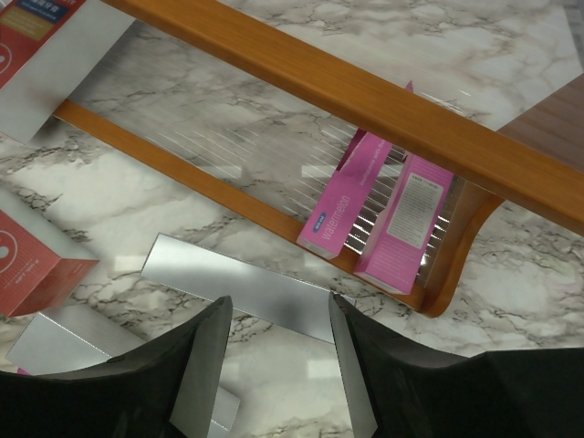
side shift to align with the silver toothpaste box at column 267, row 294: 0.012 m to the left
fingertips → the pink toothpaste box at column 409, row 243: 0.114 m
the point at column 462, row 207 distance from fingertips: 0.196 m
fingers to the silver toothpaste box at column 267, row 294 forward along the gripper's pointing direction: 0.031 m
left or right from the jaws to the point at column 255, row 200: left
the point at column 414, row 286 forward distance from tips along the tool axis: 0.046 m
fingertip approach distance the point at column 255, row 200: 0.108 m
